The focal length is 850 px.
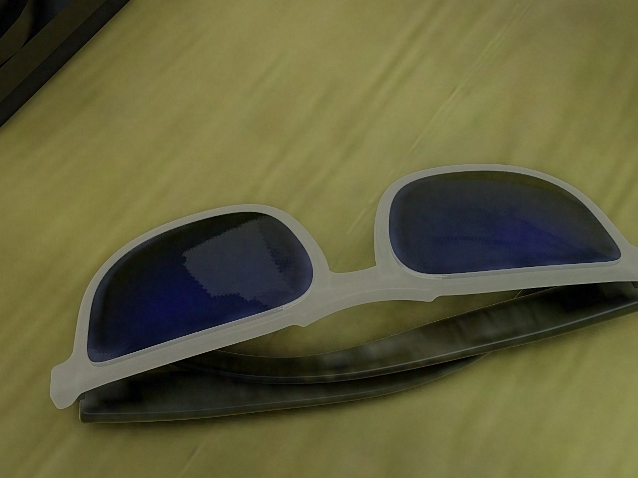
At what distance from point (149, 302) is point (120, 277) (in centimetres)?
1.5

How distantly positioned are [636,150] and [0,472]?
0.190m

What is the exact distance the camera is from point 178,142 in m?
0.238

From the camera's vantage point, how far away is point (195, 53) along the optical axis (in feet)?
0.830

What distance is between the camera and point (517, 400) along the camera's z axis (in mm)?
211

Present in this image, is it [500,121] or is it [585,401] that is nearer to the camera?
[585,401]

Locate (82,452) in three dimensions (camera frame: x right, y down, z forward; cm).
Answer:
(-5.5, 5.0, 19.9)

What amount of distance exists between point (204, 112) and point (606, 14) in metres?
0.131

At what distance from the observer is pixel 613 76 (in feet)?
0.848

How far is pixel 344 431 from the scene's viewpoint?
20.5 centimetres

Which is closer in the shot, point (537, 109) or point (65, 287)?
point (65, 287)

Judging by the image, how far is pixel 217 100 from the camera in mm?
246

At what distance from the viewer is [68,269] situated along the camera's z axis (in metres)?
0.219

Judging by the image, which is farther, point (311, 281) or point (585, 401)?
point (585, 401)

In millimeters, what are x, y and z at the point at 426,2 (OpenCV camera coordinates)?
(34, -74, 267)

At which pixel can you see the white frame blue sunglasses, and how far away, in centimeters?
[569,255], 19.4 centimeters

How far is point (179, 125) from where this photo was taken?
0.791ft

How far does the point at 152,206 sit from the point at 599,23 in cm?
15.1
